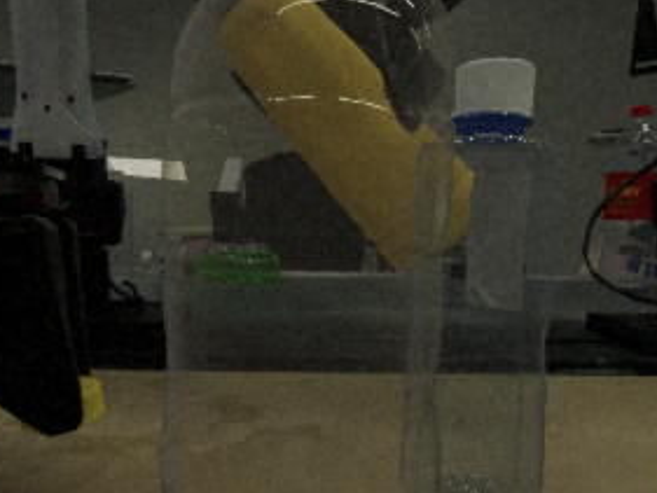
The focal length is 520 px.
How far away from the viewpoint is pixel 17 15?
14.84 inches

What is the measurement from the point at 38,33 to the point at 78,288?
26.7 centimetres

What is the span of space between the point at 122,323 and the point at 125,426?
16.1 cm

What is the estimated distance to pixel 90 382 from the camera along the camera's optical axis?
0.662 ft

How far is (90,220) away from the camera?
41.7 cm

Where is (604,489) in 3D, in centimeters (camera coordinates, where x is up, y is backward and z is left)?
(-11.5, -24.3, -12.8)

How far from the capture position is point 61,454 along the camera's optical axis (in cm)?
25.0

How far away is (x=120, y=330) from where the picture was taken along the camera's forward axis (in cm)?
43.1

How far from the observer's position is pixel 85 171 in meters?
0.405

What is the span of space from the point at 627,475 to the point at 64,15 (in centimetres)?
46.5

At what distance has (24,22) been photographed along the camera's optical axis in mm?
379

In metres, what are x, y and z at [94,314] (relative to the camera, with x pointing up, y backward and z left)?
(-0.062, -0.441, 0.208)

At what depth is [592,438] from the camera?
0.983 feet
